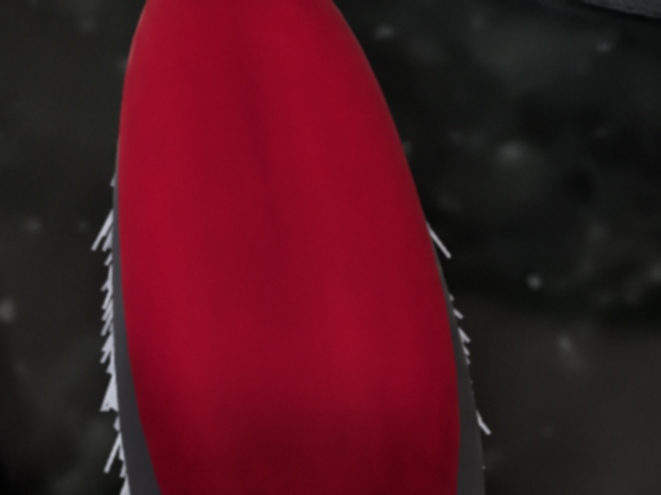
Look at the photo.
Looking at point x=463, y=249 and point x=160, y=29, what sits nearer the lens is point x=160, y=29.
From the viewpoint of this photo, point x=97, y=128 is 210 millimeters away.
The camera sees point x=281, y=138 at a depth of 134 millimeters.
